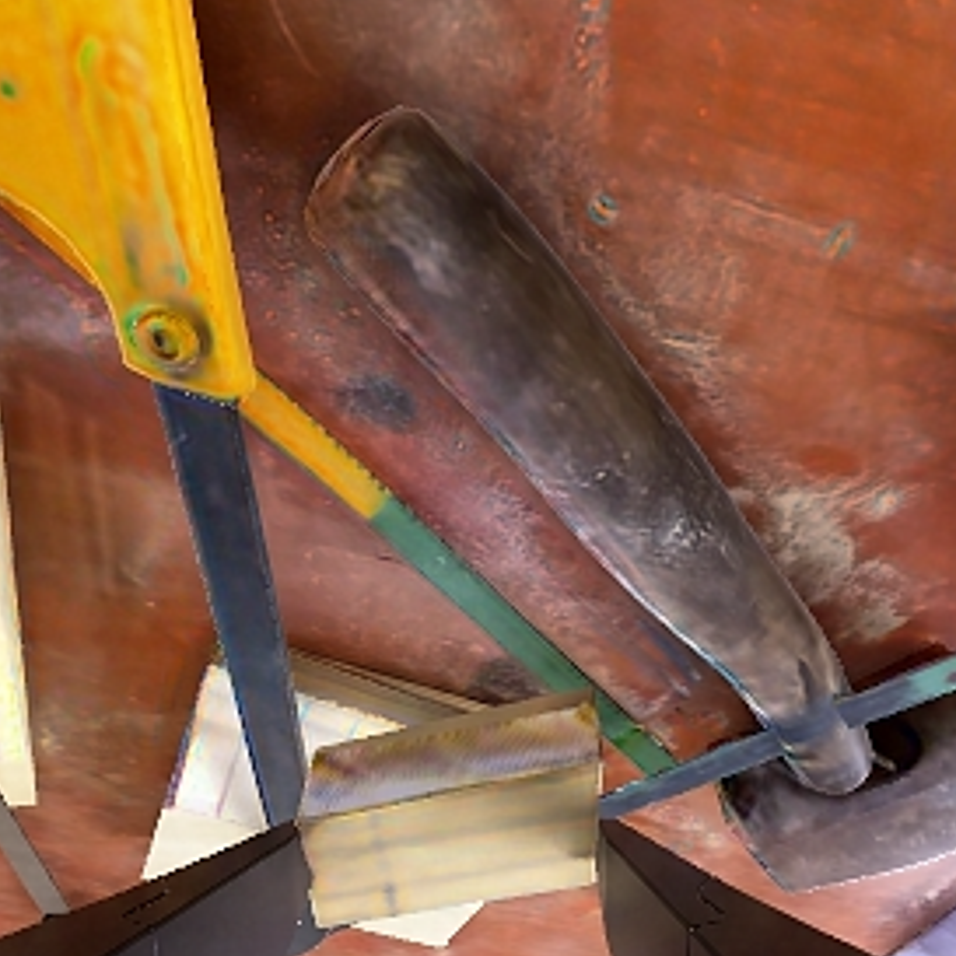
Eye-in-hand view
What's the distance between the yellow handled hacksaw seen at (89, 68) and the brown hammer seen at (439, 222) (centimetres)? Leave out the unit.
5.8
Estimate how far from the lens the yellow handled hacksaw seen at (89, 68) is. Use centimetres. Leave out the unit.
10.7
what is distance of the pale wood offcut seen at (425, 845) to the camera
Use centimetres. Leave out the unit.
12.8
How far is the brown hammer from me, looking through this camera (centimetres)? Leave out the unit.
12.8
The pale wood offcut seen at (425, 845): how wide (centimetres)? Leave out the unit.
5.5
